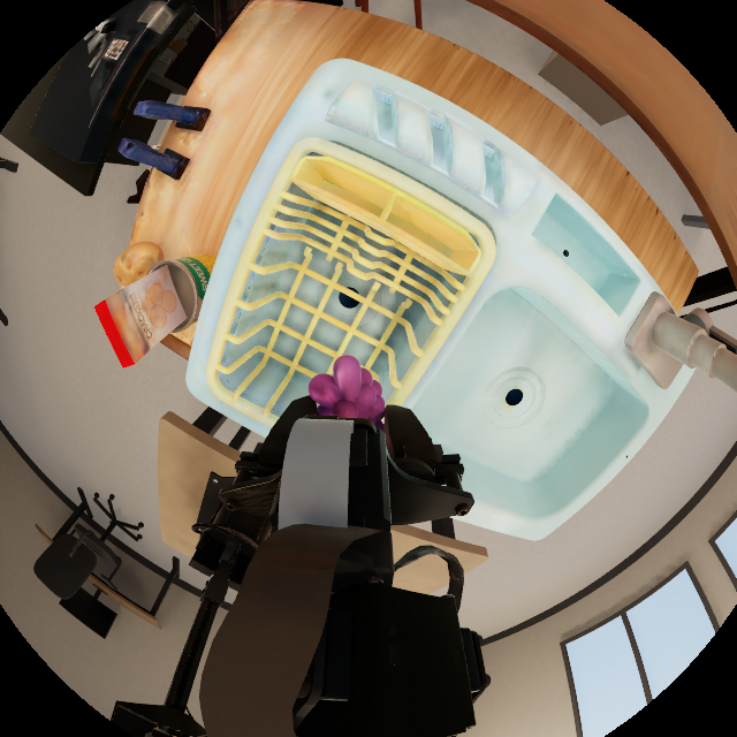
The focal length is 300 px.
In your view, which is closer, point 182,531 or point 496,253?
point 496,253

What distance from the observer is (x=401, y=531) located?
1.372ft

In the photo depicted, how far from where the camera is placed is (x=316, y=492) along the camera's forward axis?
0.060 meters

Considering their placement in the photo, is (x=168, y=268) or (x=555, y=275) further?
(x=168, y=268)

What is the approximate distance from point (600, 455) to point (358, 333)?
0.262 m

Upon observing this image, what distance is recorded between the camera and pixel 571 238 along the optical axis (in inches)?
6.78

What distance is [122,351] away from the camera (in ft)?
0.506

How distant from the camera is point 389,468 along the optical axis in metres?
0.094

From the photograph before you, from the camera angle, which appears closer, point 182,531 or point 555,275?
point 555,275

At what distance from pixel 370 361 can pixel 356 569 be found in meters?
0.188

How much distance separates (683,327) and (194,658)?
515 mm

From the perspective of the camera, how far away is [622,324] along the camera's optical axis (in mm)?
158

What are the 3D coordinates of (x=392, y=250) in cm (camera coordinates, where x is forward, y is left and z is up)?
(20.6, -1.7, 8.5)

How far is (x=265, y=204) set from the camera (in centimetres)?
14.2

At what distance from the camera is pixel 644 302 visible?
14.8cm

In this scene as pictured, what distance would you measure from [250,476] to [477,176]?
0.178 metres

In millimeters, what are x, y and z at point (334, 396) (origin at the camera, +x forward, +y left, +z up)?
(145, 16, -14)
